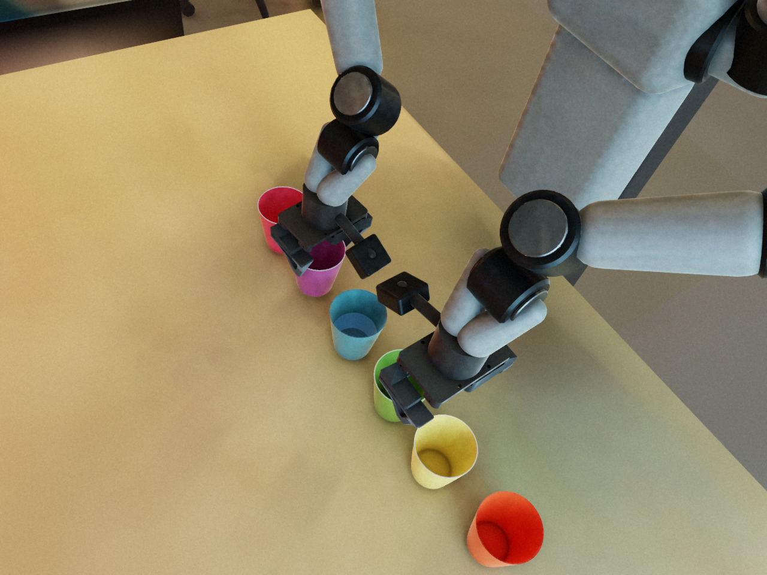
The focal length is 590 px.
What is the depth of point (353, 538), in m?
0.705
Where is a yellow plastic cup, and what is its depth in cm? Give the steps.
Location: (438, 439)
Edges: (411, 467), (472, 431)
Size in the image = √((472 − 411)² + (467 − 431)²) = 71 px
Physical size ≈ 8.9 cm
Depth = focal length × physical size / size in the image = 590 × 8.9 / 71 = 74.0 cm
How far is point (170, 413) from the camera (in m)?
0.760
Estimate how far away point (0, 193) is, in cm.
92.3
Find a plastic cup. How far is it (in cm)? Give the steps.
Location: (347, 323)
Edges: (358, 289), (358, 359)
Size in the image = 359 − 289 = 70 px
Physical size ≈ 10.1 cm
Depth = focal length × physical size / size in the image = 590 × 10.1 / 70 = 85.1 cm
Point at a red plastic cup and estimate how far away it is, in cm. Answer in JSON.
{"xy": [515, 523], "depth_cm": 71.1}
